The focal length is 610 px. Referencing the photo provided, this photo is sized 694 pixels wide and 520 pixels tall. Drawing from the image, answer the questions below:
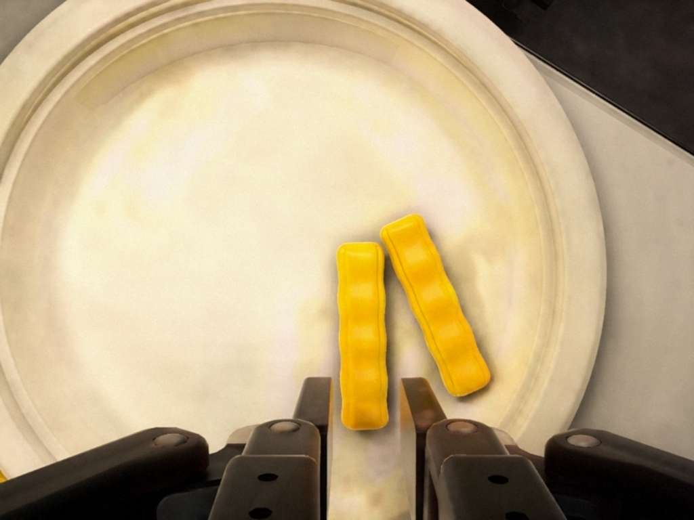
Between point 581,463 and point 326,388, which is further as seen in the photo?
point 326,388

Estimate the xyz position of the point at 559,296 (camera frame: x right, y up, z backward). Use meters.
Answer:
(0.056, -0.010, -0.161)

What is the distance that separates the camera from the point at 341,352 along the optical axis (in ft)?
0.559

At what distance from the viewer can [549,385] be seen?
0.161 meters

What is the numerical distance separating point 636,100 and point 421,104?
101.0 centimetres

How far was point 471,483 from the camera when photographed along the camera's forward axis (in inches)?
2.84

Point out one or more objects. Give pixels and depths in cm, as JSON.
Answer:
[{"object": "toy fry", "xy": [364, 373], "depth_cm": 16.9}]

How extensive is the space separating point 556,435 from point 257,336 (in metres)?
0.098

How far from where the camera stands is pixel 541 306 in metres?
0.164

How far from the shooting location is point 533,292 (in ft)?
0.547

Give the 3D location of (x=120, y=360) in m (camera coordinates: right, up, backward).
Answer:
(-0.066, -0.030, -0.178)

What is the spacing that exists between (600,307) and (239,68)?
0.119 metres

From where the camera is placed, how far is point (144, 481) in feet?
0.292

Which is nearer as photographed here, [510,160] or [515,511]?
[515,511]

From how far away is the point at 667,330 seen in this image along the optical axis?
182 millimetres

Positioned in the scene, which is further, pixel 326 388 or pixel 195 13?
pixel 195 13

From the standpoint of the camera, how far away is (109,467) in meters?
0.087

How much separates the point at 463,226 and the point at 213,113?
0.259ft
